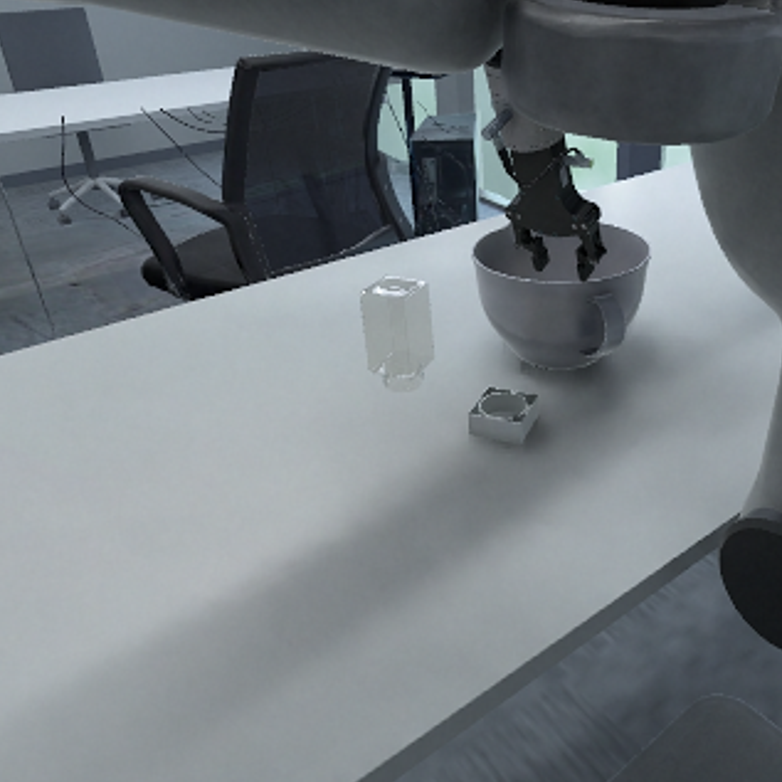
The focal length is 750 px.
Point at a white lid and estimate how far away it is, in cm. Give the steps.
Position in the image: (504, 425)
Opposite edges: (468, 409), (535, 420)
Apparent size = √((535 − 468)² + (420 − 409)²) = 68 px
Actual size ≈ 6.9 cm
Depth = focal length × actual size ÷ apparent size = 750 × 6.9 ÷ 68 = 76.1 cm
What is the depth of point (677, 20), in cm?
22.3
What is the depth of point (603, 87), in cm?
23.2
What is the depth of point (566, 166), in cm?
65.4
